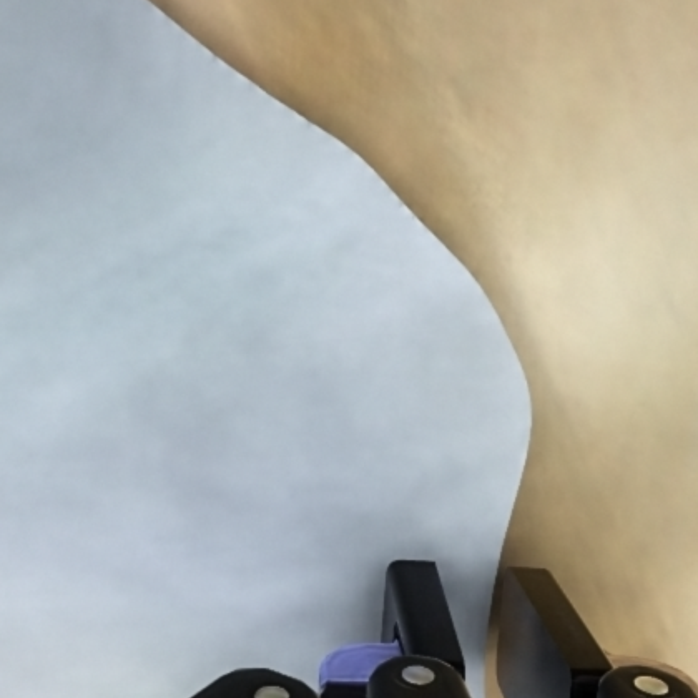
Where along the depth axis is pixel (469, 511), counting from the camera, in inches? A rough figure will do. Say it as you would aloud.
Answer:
Six inches.
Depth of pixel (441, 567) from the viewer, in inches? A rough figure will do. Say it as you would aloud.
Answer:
Six inches.
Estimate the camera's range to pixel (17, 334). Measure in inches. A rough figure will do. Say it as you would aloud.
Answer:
Six inches.
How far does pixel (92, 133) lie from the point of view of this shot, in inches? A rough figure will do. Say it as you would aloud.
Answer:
Six inches.
